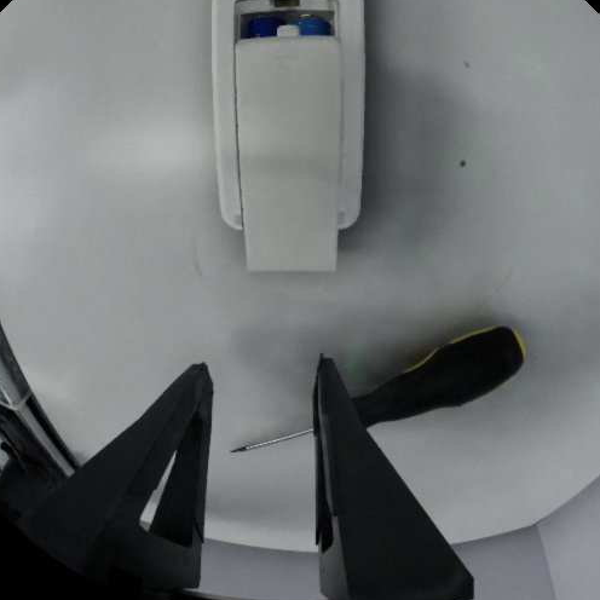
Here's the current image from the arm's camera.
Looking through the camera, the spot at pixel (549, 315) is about 10.5 cm away.
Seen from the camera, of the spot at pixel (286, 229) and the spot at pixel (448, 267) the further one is the spot at pixel (448, 267).
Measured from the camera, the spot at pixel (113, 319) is 11.6 cm away.
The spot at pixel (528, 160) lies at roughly 7.6 cm from the camera.
